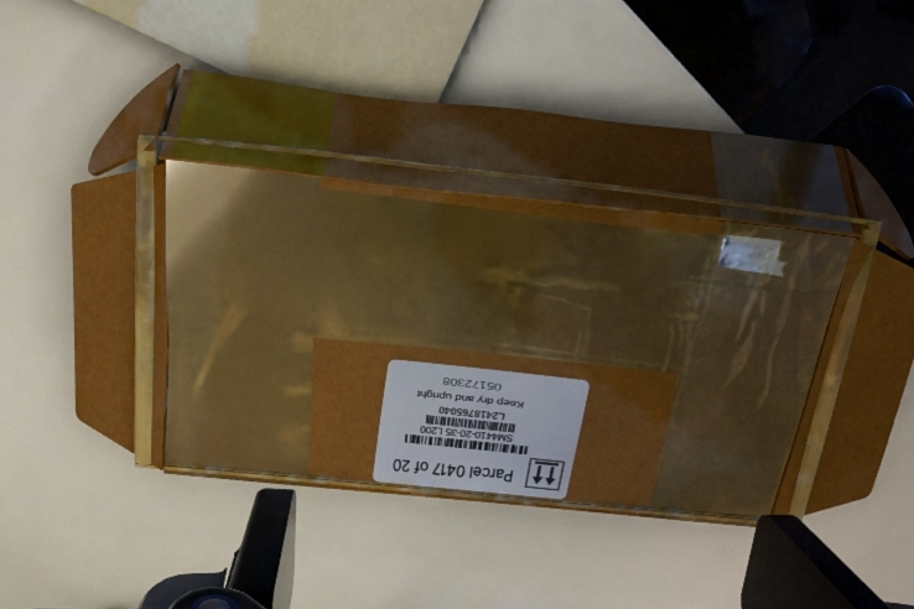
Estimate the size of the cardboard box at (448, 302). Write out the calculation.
Physical size ≈ 31.5 cm
Edges: (73, 256), (912, 360)
Size in the image = √((912 − 73)² + (360 − 256)²) = 845 px
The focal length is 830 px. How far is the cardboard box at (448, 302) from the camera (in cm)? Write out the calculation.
Distance = focal length × physical size / size in the image = 830 × 31.5 / 845 = 30.9 cm
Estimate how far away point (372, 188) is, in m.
0.285
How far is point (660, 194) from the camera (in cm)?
29.3
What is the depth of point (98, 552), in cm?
38.0
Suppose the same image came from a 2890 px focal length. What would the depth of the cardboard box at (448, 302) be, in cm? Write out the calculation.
Distance = focal length × physical size / size in the image = 2890 × 31.5 / 845 = 107.7 cm
